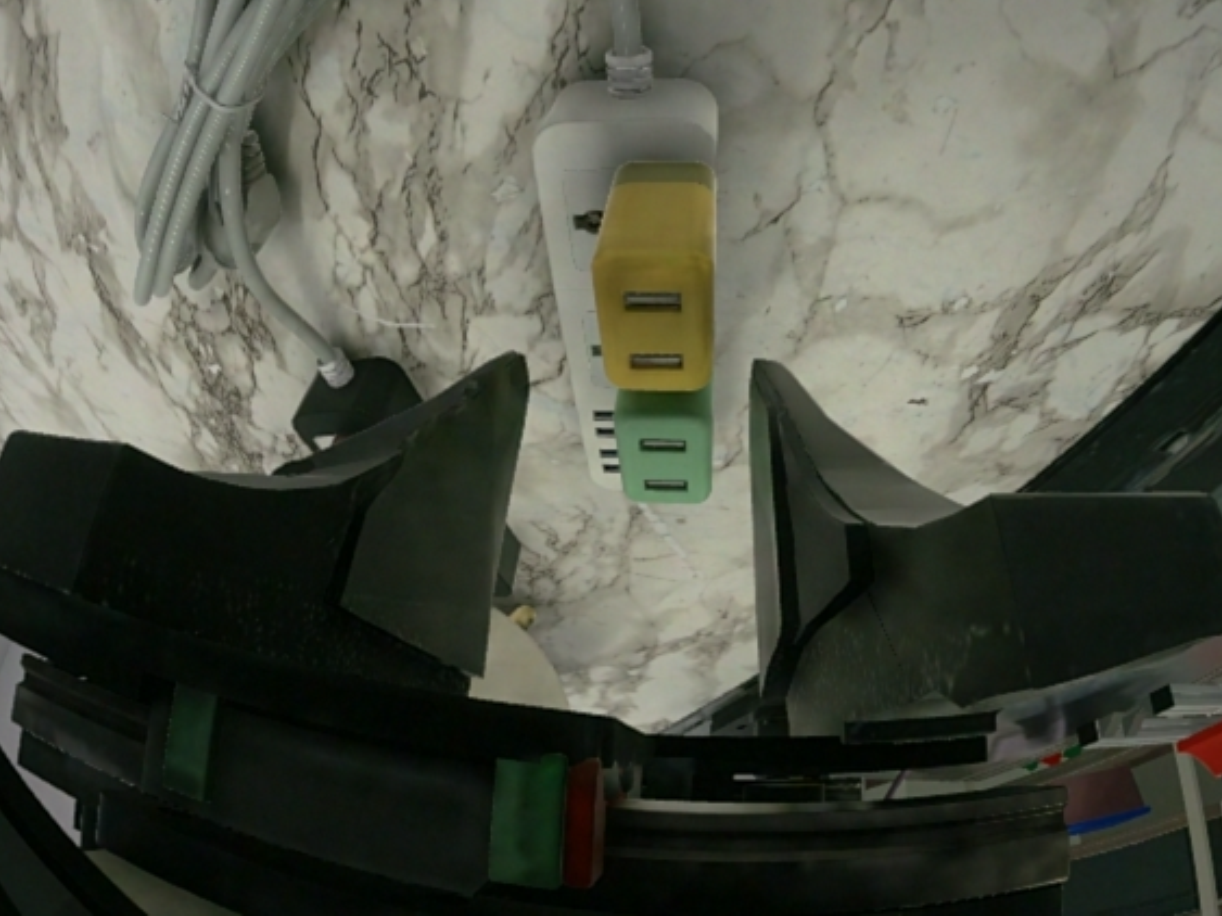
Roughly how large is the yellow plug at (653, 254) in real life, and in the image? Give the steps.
Physical size ≈ 5.8 cm
Opposite edges: (653, 160), (653, 390)
Size in pixels = 390 - 160 = 230 px
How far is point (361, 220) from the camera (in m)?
0.22
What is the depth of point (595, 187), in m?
0.18
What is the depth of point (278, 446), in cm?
32.1
